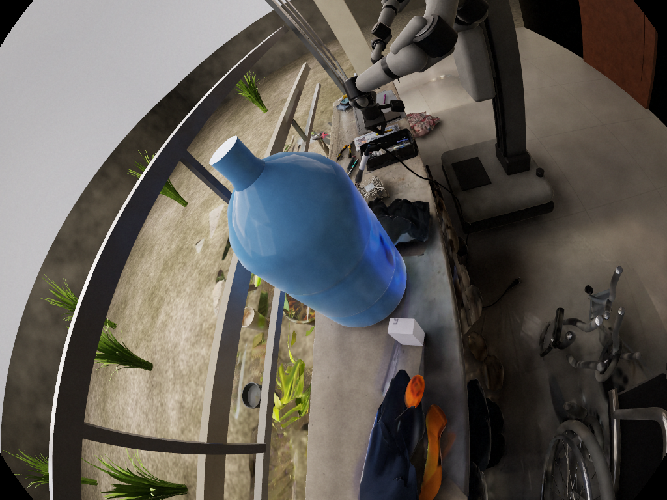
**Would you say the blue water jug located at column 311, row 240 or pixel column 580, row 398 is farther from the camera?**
Pixel column 580, row 398 lies farther out.

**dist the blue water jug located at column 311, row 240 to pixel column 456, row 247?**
Looks like 23.7 in.

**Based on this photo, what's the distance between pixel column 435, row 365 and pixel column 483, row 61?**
Close to 35.8 in.

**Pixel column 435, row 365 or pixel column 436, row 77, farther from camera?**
Probably pixel column 436, row 77.

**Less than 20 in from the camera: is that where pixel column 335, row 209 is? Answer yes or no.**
Yes.

